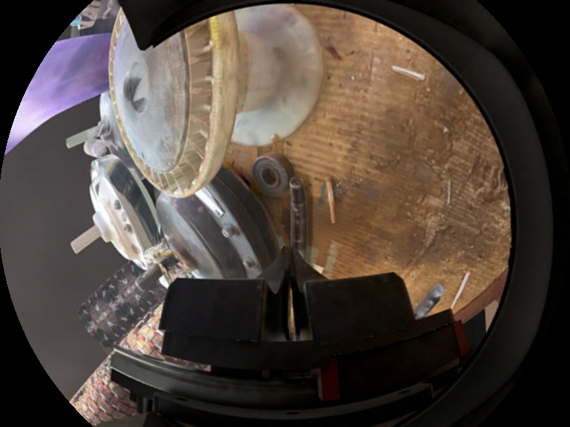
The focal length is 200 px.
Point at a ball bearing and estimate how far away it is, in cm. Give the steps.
Pixel: (271, 183)
Edges: (264, 154), (283, 193)
Apparent size = sqrt((283 - 264)^2 + (193 - 154)^2) = 43 px
Actual size: about 3.4 cm
Depth = focal length * actual size / apparent size = 200 * 3.4 / 43 = 15.8 cm
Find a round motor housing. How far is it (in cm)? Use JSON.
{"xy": [130, 216], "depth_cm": 15.9}
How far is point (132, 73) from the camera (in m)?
0.06
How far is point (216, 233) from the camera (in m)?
0.15
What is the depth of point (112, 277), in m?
0.29
